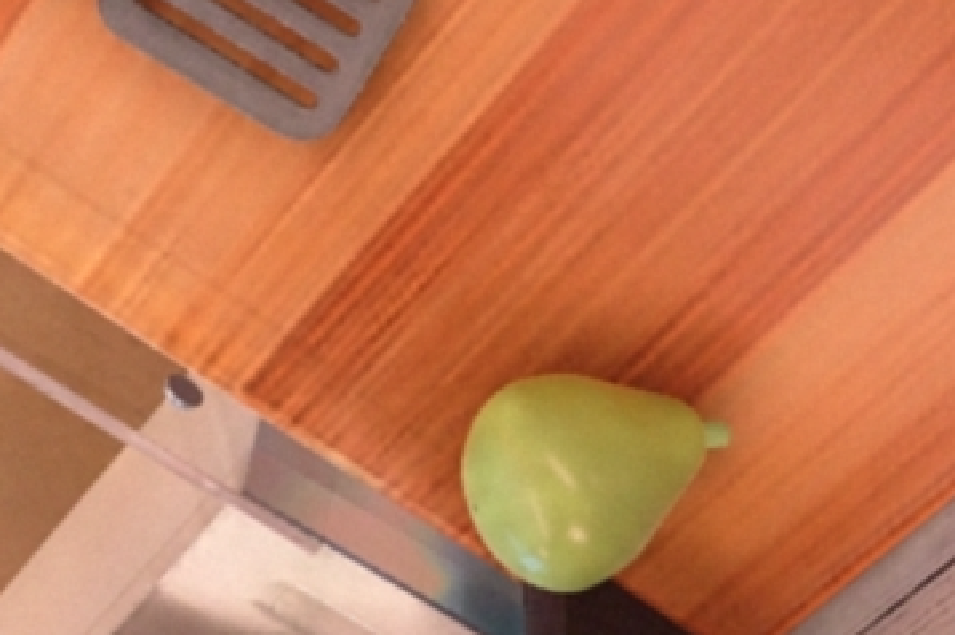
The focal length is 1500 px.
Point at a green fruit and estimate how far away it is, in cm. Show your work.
Pixel: (588, 505)
Edge pixels: (496, 560), (634, 389)
Size in pixels = sqrt((634 - 496)**2 + (560 - 389)**2) = 220 px
True size ~ 3.4 cm
Distance = focal length * true size / size in pixels = 1500 * 3.4 / 220 = 23.2 cm
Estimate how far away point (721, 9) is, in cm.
21.5
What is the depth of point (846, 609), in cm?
26.7
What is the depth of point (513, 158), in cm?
22.7
